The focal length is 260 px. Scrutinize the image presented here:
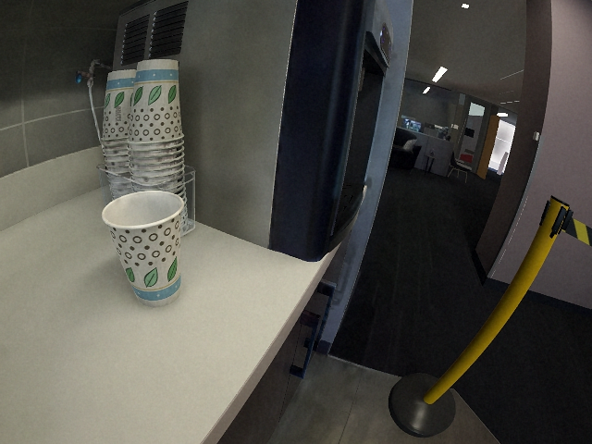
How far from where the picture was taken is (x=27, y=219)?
1.130 feet

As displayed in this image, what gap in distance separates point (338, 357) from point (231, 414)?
43.92 inches

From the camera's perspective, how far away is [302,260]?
385 millimetres

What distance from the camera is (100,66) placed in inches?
16.44

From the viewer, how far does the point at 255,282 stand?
1.069 feet

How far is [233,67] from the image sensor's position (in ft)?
1.020

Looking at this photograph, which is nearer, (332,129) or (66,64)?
(332,129)

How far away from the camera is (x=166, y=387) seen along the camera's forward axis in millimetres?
175

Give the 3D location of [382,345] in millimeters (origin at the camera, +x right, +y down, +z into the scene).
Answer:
(467, 667, 1229)

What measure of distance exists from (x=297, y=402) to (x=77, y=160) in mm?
1151

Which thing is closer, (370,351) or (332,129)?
(332,129)

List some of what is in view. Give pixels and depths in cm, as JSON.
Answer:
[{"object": "single paper cup", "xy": [129, 218], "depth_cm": 25.4}]

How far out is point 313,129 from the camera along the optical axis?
1.001ft

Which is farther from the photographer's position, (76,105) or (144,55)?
(76,105)

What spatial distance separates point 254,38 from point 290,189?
219 mm

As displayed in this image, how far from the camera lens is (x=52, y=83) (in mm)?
321

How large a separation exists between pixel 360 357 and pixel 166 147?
1.258 m

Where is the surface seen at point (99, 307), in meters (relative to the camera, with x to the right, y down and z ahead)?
(-0.233, 0.101, 0.231)
